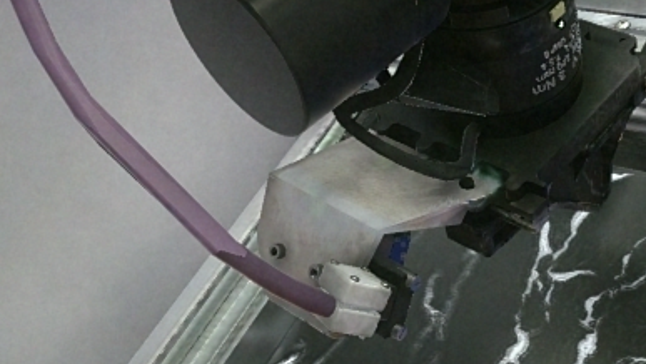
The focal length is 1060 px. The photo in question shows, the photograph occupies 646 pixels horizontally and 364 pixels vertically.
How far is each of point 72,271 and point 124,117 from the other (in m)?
0.091

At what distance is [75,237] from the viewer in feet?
1.989

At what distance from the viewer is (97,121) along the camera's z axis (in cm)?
30.5

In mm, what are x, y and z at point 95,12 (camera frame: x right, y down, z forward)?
(-121, -90, 589)

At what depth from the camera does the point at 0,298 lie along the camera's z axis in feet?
1.870

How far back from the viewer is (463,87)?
13.41 inches

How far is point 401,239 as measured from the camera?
0.352 m

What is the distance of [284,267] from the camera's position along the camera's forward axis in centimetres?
35.9

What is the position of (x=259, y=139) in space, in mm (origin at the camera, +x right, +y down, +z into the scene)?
(-42, -29, 731)

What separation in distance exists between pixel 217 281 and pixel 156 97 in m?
0.117

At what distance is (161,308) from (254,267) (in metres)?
0.384

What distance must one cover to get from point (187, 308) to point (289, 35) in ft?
1.286

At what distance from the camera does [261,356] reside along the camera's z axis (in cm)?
56.1

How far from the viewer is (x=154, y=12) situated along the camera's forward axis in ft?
2.054

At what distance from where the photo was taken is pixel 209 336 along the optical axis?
2.039ft

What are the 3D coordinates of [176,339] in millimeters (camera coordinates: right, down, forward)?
(-86, 94, 639)

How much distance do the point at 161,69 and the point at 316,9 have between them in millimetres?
374
